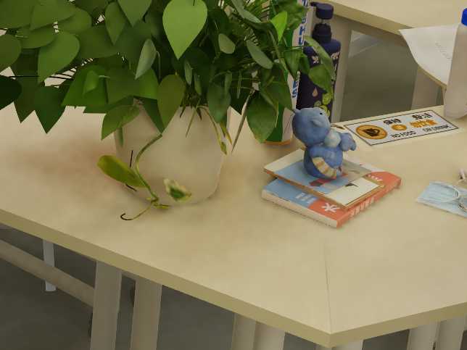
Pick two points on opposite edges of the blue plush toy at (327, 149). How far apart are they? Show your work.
Real span ≈ 12.2 cm
Edges: (314, 107), (336, 176)
Span in pixels = √((336 - 314)² + (176 - 107)²) = 72 px
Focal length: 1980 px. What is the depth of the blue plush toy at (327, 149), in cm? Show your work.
Depth = focal length · real span / span in pixels = 1980 · 12.2 / 72 = 335.5 cm
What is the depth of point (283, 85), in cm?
318.1
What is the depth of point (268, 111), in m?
3.119
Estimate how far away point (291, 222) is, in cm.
322.9
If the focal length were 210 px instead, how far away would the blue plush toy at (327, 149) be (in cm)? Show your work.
Depth = focal length · real span / span in pixels = 210 · 12.2 / 72 = 35.6 cm
